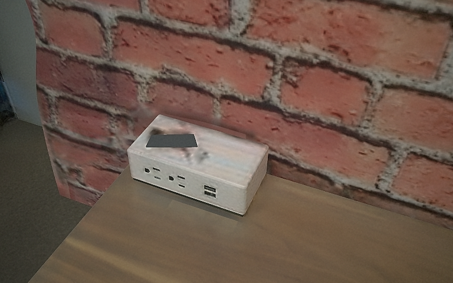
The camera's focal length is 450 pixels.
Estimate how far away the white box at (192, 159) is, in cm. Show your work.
True span ≈ 14.5 cm
Edge pixels: (134, 140), (260, 182)
Apparent span = √((260 - 134)² + (182 - 140)²) = 133 px
Distance = focal length × true span / apparent span = 450 × 14.5 / 133 = 49.1 cm
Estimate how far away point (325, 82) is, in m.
0.44
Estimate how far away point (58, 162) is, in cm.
71.6
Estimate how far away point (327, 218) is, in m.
0.48
